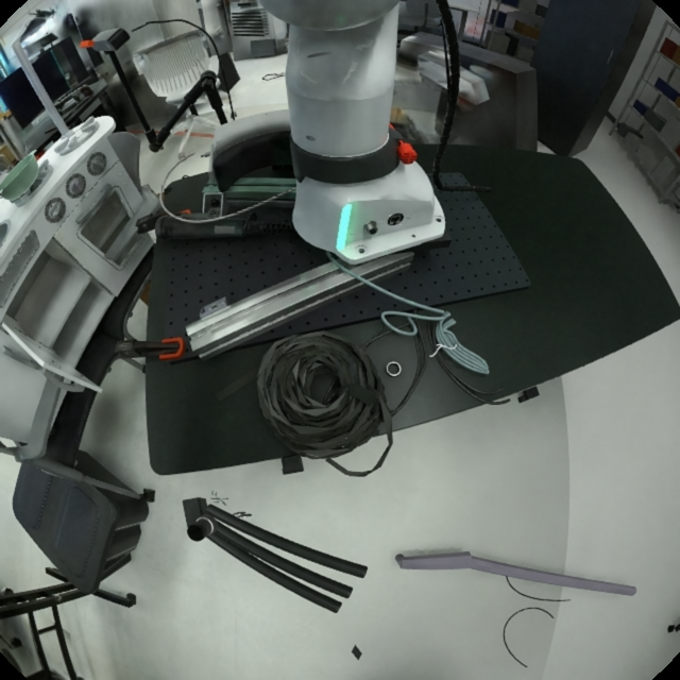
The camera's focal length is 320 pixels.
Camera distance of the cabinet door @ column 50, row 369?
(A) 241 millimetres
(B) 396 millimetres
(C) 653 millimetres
B
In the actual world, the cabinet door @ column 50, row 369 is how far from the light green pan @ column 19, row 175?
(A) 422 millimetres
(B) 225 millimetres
A
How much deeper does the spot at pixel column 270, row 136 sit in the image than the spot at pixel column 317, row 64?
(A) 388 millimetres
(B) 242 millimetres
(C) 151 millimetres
B
